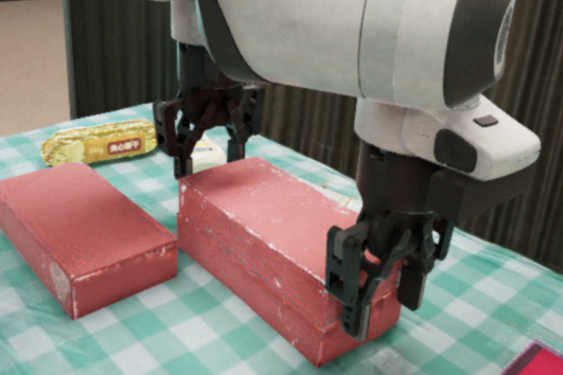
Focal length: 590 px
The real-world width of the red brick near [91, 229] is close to 12.4 centimeters.
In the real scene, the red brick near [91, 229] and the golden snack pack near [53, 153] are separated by 26.0 centimeters, point to point.
